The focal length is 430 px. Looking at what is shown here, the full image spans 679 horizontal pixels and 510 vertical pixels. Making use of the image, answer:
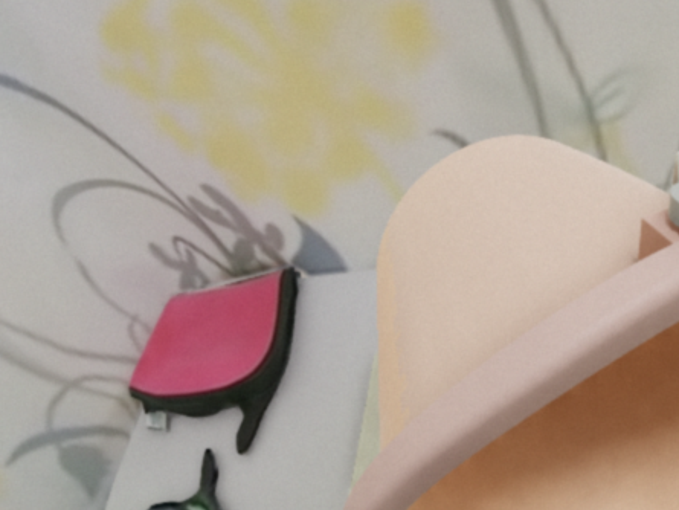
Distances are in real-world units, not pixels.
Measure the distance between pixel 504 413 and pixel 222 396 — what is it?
29.4 cm

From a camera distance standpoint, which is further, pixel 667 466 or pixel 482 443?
pixel 667 466

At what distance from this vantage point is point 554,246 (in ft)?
0.326

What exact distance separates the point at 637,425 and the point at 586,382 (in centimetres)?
4.5

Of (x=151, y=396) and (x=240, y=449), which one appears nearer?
(x=240, y=449)

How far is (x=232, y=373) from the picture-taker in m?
0.319

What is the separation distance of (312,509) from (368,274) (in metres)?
0.204

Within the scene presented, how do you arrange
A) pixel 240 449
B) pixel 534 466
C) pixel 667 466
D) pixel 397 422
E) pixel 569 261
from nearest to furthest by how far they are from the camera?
pixel 569 261 → pixel 397 422 → pixel 667 466 → pixel 534 466 → pixel 240 449

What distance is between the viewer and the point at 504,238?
116 millimetres

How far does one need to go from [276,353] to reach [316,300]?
0.071 m

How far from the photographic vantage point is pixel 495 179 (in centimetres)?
14.8

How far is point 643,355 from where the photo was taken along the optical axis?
193mm

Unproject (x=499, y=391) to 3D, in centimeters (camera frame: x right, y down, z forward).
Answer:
(2.8, 2.3, 6.7)

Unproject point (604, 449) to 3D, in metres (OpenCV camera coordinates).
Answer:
(0.147, 0.105, 0.186)

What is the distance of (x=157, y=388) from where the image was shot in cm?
33.2

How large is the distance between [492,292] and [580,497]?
0.163 m

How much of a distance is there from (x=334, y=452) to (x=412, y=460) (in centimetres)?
22.5

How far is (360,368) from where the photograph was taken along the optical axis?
31.7 cm

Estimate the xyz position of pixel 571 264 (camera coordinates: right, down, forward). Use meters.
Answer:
(0.055, 0.002, 0.091)

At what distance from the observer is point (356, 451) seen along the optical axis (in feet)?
0.893

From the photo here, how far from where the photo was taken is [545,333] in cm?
6.7

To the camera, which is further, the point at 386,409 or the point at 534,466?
the point at 534,466

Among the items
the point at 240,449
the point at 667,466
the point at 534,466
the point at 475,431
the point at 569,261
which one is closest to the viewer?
the point at 475,431
